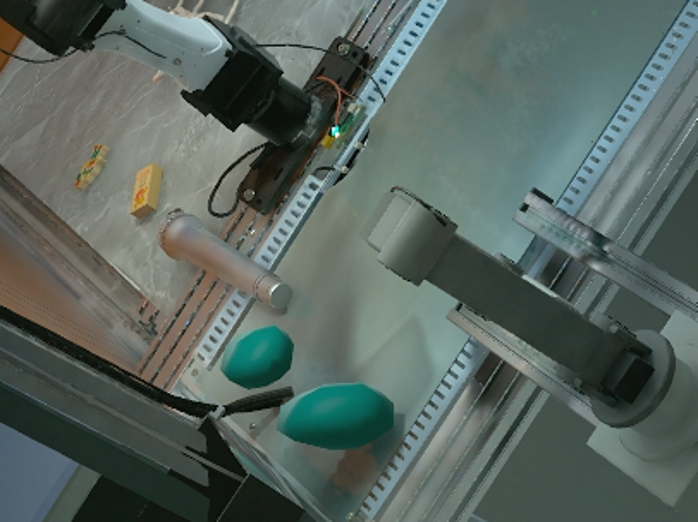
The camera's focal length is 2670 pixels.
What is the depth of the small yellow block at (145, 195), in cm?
312.3
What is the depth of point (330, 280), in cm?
263.0
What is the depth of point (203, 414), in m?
2.589
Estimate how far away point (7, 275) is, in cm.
294.9
